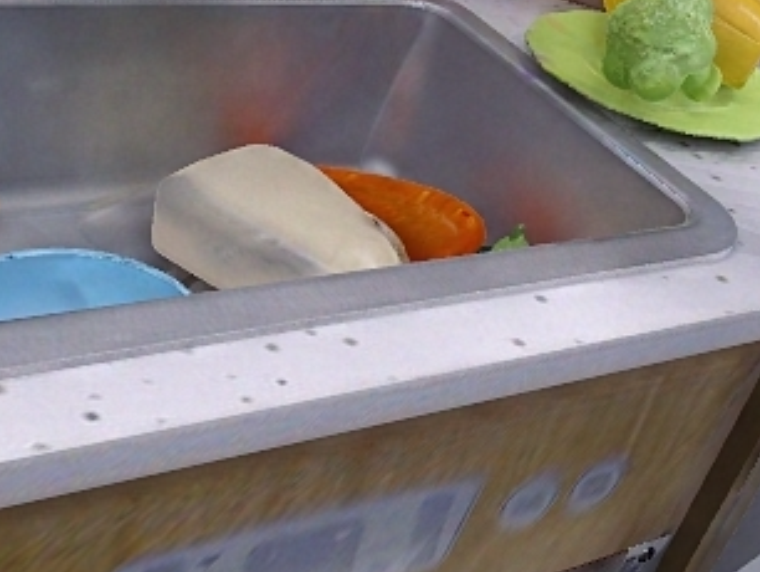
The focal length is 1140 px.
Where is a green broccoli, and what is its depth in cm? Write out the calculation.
Pixel: (664, 48)
Edge pixels: (606, 41), (714, 41)
Apparent size = 714 - 606 = 108 px
Physical size ~ 3.6 cm
Depth = focal length * physical size / apparent size = 1140 * 3.6 / 108 = 38.0 cm
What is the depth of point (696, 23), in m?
0.368
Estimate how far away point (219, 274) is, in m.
0.367
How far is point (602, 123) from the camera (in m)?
0.382
